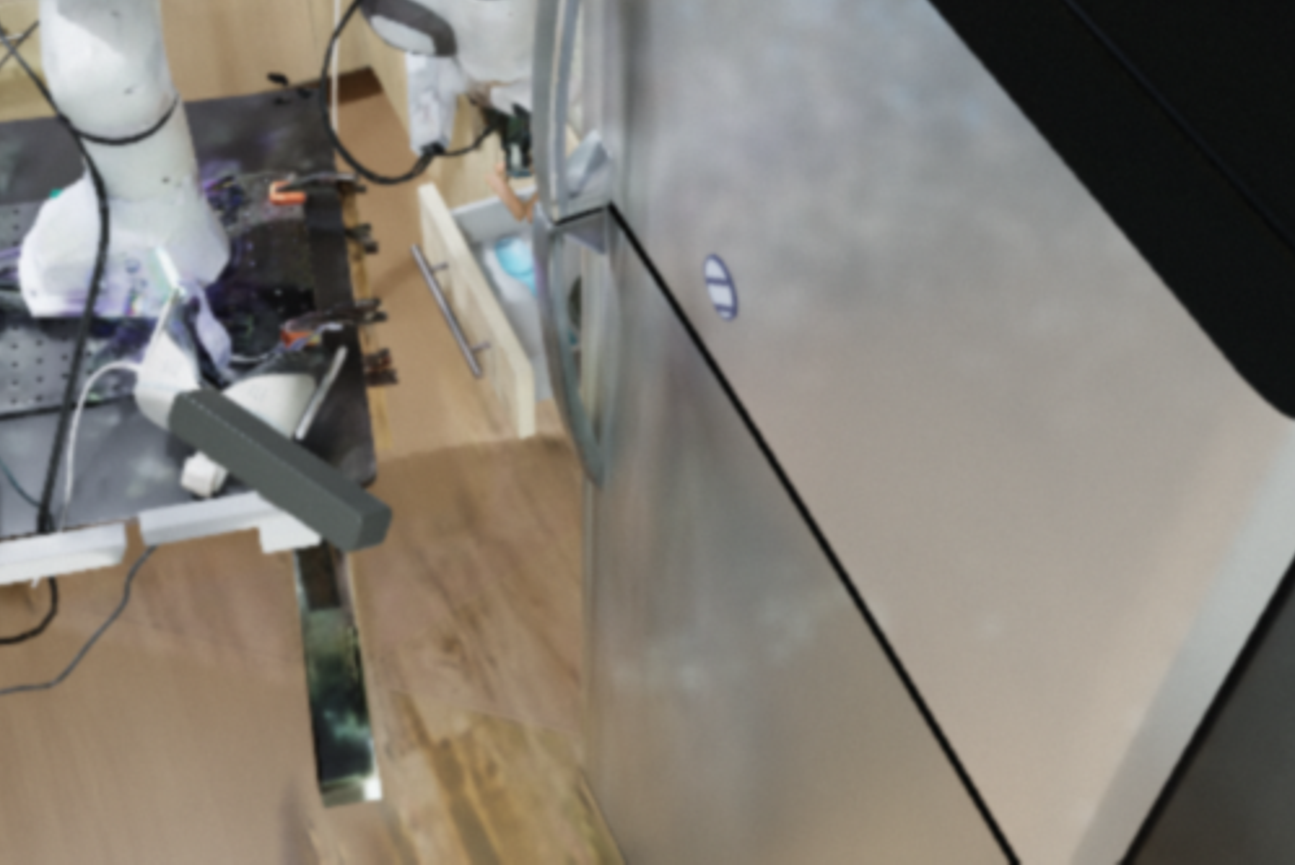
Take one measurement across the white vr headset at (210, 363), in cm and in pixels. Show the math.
Actual size ≈ 18.7 cm
Endpoints: (148, 345), (322, 397)
Size in the image = sqrt((322 - 148)^2 + (397 - 345)^2) = 182 px
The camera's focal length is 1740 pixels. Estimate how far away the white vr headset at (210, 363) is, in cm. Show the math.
Distance = focal length * actual size / size in the image = 1740 * 18.7 / 182 = 178.8 cm
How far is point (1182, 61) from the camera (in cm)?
86.9
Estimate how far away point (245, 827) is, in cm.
232.2
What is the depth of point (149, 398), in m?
1.736
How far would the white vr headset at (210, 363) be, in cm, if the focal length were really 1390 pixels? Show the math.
Distance = focal length * actual size / size in the image = 1390 * 18.7 / 182 = 142.8 cm
